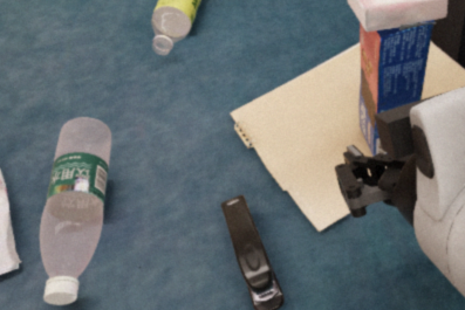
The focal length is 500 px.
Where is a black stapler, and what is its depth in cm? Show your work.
Position in the image: (259, 261)
Edges: (236, 260), (265, 250)
Size in pixels = sqrt((265 - 236)^2 + (260 - 250)^2) = 31 px
Physical size: about 2.9 cm
Depth = focal length * physical size / size in pixels = 500 * 2.9 / 31 = 46.8 cm
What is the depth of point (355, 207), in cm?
39.1
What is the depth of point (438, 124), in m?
0.290
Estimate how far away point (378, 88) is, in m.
0.490
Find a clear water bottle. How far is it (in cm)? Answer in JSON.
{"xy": [62, 236], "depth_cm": 51.7}
